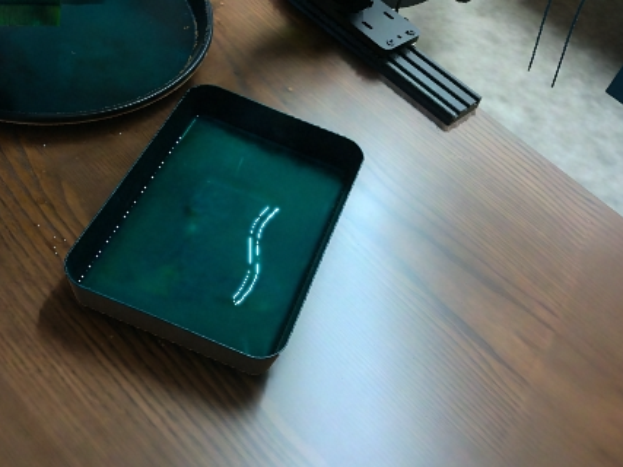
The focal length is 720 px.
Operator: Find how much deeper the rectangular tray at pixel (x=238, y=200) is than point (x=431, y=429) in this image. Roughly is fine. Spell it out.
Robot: Nine centimetres.
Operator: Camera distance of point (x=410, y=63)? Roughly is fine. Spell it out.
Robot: Eighty-six centimetres.
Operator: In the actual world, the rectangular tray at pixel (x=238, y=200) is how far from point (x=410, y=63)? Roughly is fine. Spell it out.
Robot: Thirty-two centimetres.
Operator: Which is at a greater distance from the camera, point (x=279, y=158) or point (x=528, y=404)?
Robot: Point (x=279, y=158).
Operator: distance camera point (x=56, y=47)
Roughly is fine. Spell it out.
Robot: Seventy-six centimetres.
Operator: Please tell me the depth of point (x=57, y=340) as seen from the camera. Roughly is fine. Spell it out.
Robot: Fifty-six centimetres.
